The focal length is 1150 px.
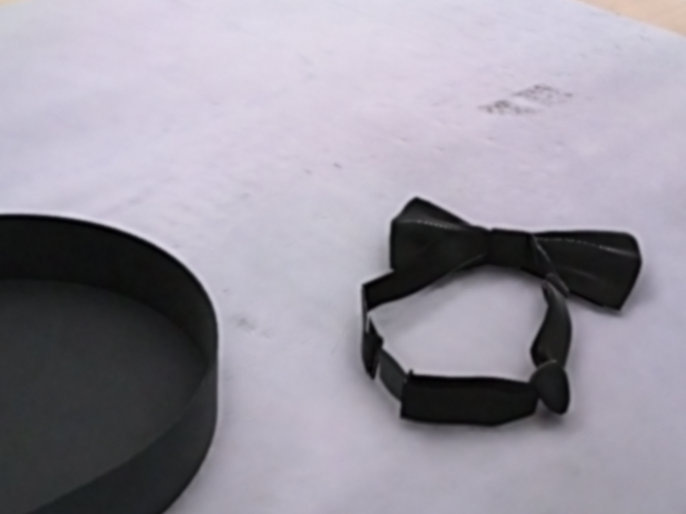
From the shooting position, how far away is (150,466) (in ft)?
1.069

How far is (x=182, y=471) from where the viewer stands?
34.4cm

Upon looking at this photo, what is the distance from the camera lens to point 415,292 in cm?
44.0

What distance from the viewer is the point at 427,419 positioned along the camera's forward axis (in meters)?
0.378

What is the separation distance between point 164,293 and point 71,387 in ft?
0.166

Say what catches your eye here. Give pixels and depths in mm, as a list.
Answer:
- black bow tie (489, 401): 379 mm

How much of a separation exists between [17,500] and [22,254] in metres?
0.120

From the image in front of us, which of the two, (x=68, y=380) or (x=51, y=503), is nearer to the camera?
(x=51, y=503)

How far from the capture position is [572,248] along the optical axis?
0.455 metres

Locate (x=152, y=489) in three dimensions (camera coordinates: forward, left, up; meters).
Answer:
(0.331, 0.055, -0.067)

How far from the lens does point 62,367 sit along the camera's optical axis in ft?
1.294

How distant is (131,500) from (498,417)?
0.125 metres

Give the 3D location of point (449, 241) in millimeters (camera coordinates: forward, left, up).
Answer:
(450, -42, 6)

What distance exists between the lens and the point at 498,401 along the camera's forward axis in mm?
379

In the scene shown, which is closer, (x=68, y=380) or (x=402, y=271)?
(x=68, y=380)

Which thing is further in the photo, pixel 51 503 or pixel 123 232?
pixel 123 232

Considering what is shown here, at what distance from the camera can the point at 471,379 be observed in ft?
1.246

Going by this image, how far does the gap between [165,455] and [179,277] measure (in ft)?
0.290
